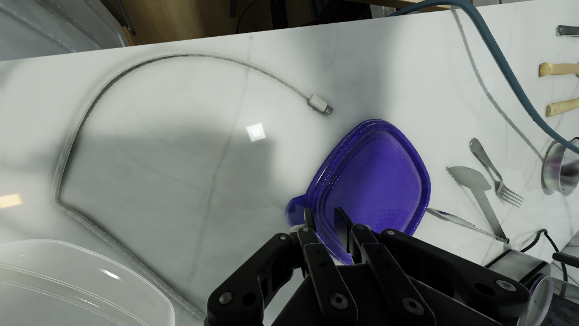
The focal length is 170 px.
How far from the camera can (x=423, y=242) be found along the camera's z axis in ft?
0.324

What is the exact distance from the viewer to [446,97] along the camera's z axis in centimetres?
25.0

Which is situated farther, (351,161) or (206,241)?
(351,161)

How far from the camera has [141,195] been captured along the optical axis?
0.437 ft

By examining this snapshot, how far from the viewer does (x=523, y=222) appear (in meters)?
0.383

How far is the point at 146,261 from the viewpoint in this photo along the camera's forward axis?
139 millimetres

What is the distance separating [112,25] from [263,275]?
94.9 centimetres

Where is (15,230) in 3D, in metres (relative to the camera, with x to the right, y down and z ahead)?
(-0.178, 0.044, 0.112)

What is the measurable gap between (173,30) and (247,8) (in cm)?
59.1

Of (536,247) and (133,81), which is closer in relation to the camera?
(133,81)

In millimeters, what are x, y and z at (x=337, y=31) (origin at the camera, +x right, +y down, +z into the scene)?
(50, -136, 179)

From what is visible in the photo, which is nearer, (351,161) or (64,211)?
(64,211)

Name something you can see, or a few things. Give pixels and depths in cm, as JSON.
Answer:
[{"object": "wooden utensil", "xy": [562, 107], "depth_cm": 37.9}, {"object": "fork", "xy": [475, 147], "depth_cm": 28.1}]

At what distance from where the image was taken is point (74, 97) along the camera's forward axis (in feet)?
0.378

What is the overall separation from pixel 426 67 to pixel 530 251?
553 millimetres

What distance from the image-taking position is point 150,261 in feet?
0.459

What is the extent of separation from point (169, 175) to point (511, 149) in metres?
0.559

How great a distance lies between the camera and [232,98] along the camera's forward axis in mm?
150
